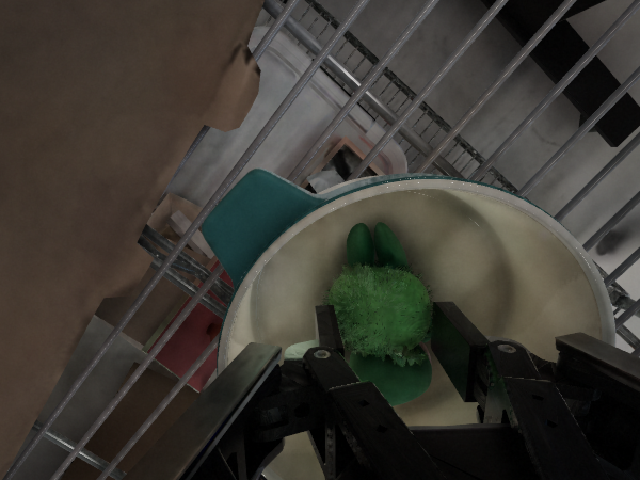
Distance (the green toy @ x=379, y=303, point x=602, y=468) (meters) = 0.09
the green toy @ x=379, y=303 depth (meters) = 0.16
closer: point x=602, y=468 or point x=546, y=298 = point x=602, y=468
